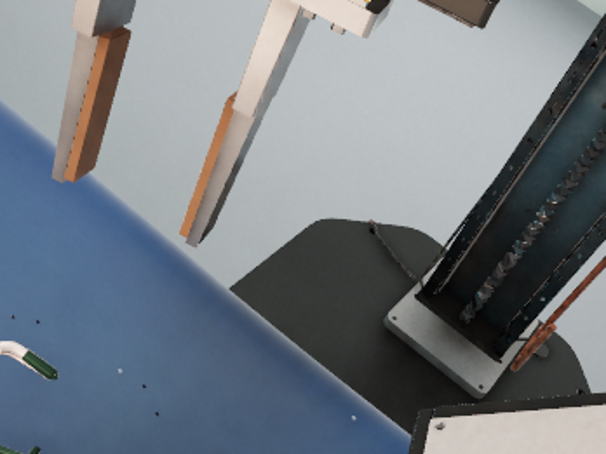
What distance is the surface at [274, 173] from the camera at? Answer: 1.70 meters
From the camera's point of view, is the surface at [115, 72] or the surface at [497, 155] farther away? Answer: the surface at [497, 155]
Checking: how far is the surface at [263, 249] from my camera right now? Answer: 1.54 meters
